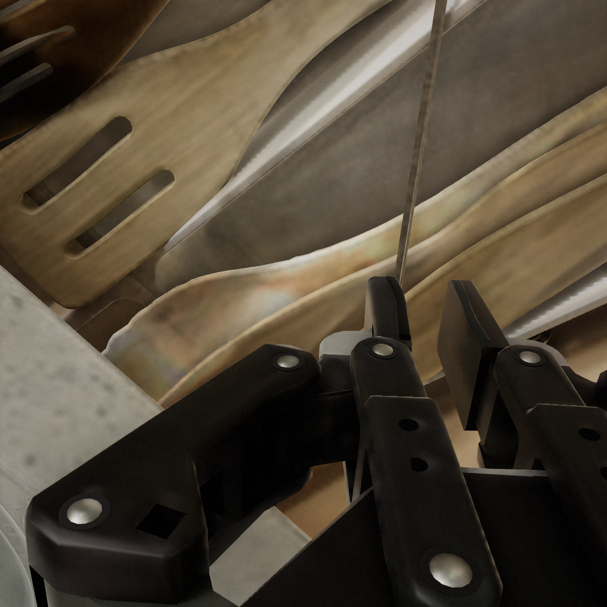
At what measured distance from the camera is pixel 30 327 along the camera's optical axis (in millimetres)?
153

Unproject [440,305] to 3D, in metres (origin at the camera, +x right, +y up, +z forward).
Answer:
(0.045, -0.001, 0.219)

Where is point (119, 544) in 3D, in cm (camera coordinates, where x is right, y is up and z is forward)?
(-2.3, -3.0, 8.2)

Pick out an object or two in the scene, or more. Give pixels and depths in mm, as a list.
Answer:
- wooden utensil (223, 88): 209 mm
- skewer (438, 20): 169 mm

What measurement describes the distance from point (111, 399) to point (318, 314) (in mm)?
89

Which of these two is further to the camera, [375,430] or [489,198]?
[489,198]

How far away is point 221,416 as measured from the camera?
0.347ft

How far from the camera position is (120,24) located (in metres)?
0.20

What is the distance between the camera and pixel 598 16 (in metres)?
0.20

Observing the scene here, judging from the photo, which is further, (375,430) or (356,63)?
(356,63)

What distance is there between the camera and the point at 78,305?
0.25 meters

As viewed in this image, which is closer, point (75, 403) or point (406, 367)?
point (406, 367)

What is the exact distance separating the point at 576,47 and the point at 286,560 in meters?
0.18

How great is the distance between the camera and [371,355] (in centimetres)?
12.5

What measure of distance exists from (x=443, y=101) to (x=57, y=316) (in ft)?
0.48

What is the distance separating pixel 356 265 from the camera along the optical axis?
0.22 metres

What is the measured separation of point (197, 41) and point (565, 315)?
0.477ft

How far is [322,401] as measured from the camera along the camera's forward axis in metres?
0.12
